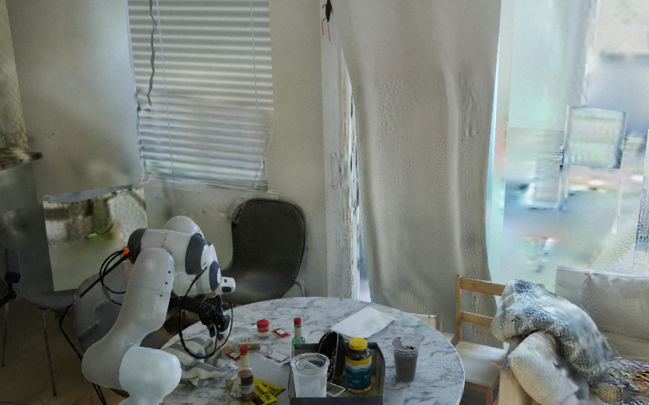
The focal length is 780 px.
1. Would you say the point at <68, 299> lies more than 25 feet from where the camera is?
no
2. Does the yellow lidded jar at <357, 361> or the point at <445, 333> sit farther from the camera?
the point at <445, 333>
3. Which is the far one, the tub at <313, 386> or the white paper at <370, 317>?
the white paper
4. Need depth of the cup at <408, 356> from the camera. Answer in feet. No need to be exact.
approx. 8 feet
